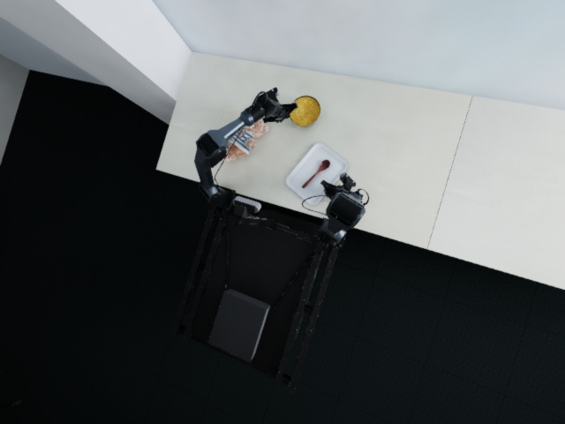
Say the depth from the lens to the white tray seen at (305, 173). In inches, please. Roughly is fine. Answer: From the viewpoint of this photo, the white tray seen at (305, 173) is 44 in away.
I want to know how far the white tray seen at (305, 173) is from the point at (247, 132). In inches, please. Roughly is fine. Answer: Taking depth into account, the white tray seen at (305, 173) and the point at (247, 132) are 14 in apart.
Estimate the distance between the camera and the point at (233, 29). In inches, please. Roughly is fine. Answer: The distance between the lens and the point at (233, 29) is 41 in.
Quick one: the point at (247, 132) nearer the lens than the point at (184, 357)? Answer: yes
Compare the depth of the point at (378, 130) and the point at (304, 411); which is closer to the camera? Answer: When the point at (378, 130) and the point at (304, 411) are compared by distance to the camera, the closer is the point at (378, 130).
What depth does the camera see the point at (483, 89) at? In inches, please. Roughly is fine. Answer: Relative to the camera, the point at (483, 89) sits at a depth of 38 in.
